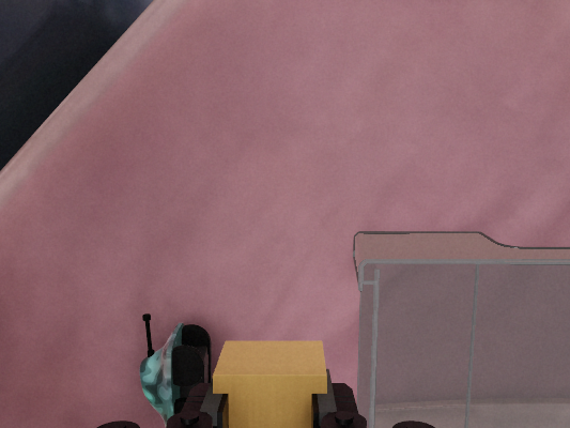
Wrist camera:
depth from camera for the spot at pixel <173, 424>
Use m.
Approx. 0.163 m

What distance is the yellow block located at <294, 368> from the camera at (m)?
Approx. 0.190 m

Estimate the real-world distance between the spot at pixel <197, 368> and the yellow block located at <294, 368>. Use m.
Approx. 0.123 m

Depth estimate for the spot at pixel <234, 404>, please. Use m.
Approx. 0.186 m

So how far away from us is the spot at pixel <197, 368> in this picture (m)?
Approx. 0.301 m

Which is nearer to the camera, would you say: the spot at pixel <324, 384> or the spot at pixel <167, 399>?
The spot at pixel <324, 384>

Is it the case that the spot at pixel <253, 348> is closer to the camera than the spot at pixel <351, 423>?
No

how far apart the spot at pixel <173, 424> and the spot at pixel <253, 348>
Use m.
Approx. 0.051 m

